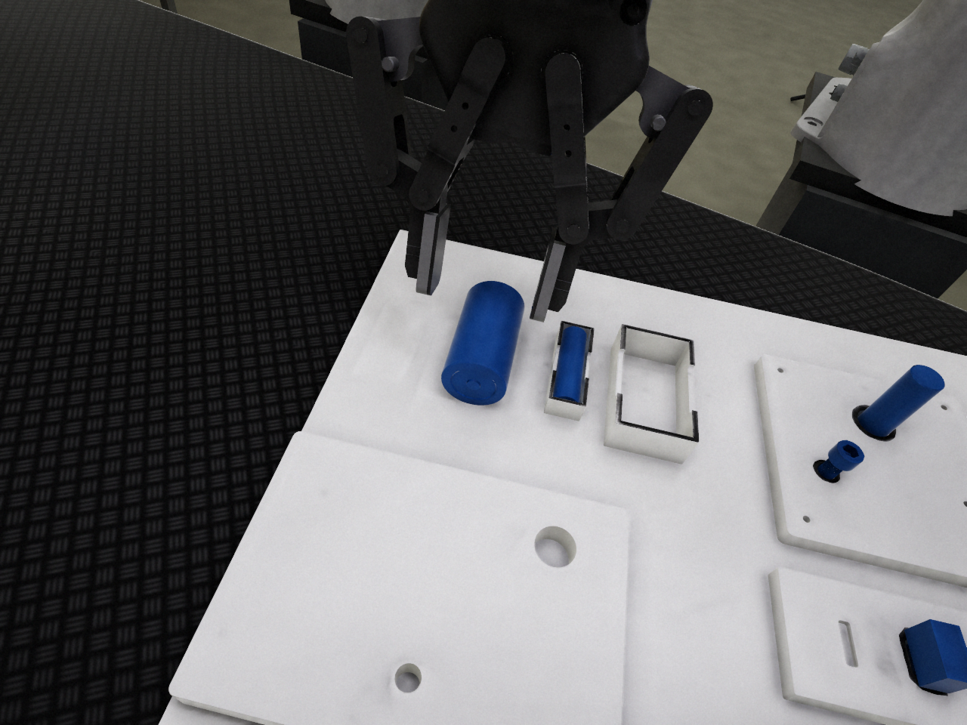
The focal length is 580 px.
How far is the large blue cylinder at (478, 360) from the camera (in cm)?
30.1
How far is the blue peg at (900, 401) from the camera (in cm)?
27.4
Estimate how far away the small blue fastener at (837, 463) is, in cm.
27.1
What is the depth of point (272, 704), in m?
0.191
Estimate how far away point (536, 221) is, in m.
0.408
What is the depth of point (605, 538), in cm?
24.1
